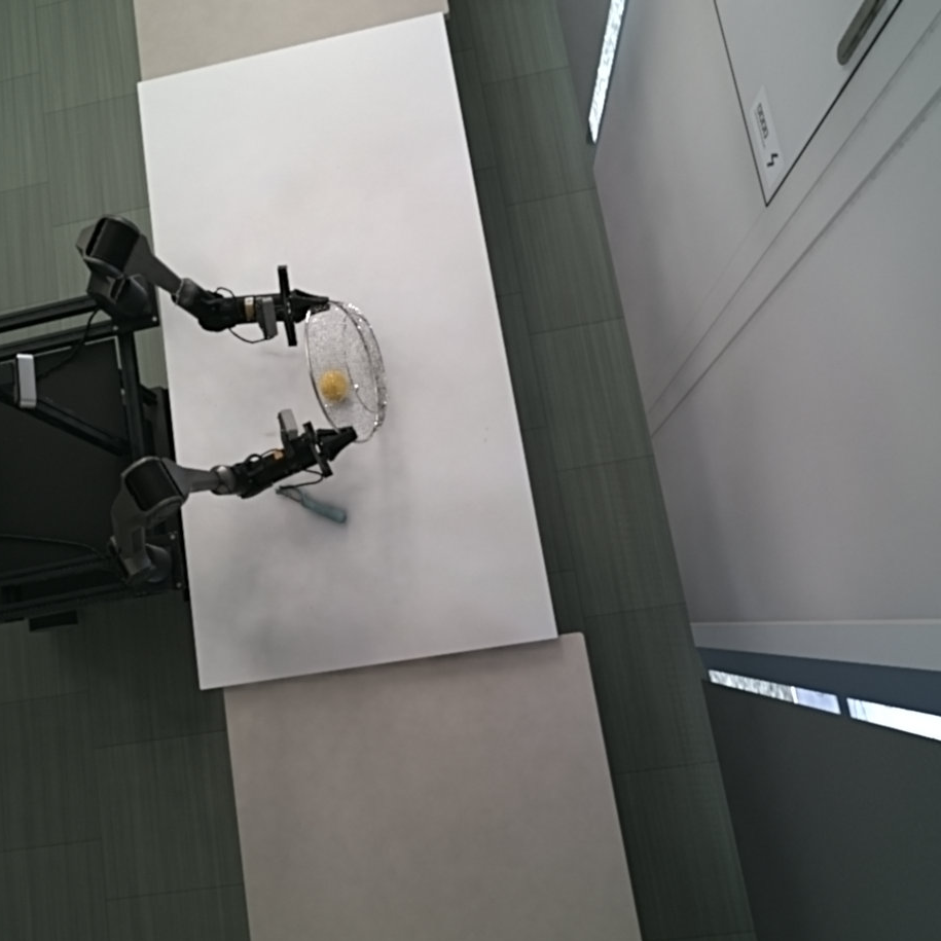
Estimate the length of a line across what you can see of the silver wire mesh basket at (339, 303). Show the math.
Real span ≈ 27.0 cm
Edge pixels: (345, 303), (375, 433)
Apparent span = √((375 − 345)² + (433 − 303)²) = 133 px
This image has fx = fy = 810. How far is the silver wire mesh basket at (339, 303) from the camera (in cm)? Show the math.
Depth = focal length × real span / apparent span = 810 × 27.0 / 133 = 164.4 cm
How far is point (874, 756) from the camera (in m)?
1.246
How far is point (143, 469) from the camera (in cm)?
135.4
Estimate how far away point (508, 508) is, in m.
1.660
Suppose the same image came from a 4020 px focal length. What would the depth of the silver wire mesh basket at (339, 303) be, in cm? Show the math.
Depth = focal length × real span / apparent span = 4020 × 27.0 / 133 = 816.1 cm
